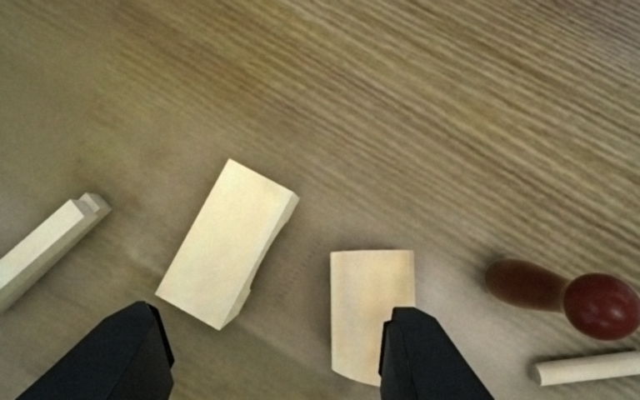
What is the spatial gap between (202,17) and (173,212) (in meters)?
0.095

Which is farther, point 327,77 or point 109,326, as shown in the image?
point 327,77

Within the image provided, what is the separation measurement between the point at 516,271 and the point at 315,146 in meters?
0.099

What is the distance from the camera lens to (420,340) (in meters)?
0.077

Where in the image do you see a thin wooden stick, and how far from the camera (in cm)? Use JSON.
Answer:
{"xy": [569, 367], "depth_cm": 15.8}

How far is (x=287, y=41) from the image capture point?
183 millimetres

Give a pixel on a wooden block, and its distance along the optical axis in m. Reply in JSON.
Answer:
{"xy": [211, 291], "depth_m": 0.146}

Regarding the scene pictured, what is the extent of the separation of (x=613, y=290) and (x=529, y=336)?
7.8cm

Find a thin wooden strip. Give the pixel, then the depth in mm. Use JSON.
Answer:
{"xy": [41, 253], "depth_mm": 159}

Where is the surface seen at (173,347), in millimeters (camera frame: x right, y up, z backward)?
(-66, -67, -173)

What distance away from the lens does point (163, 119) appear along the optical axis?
7.17 inches

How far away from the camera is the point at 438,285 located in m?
0.171

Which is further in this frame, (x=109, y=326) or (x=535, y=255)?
(x=535, y=255)

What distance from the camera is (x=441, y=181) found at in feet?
0.573

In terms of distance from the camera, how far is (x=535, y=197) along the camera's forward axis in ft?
0.566

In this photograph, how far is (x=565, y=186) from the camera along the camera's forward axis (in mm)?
172

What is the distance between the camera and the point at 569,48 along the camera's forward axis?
178 mm

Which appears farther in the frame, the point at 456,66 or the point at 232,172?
the point at 456,66

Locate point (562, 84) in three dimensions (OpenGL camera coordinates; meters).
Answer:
(0.112, 0.053, -0.176)

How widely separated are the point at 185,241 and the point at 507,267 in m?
0.127
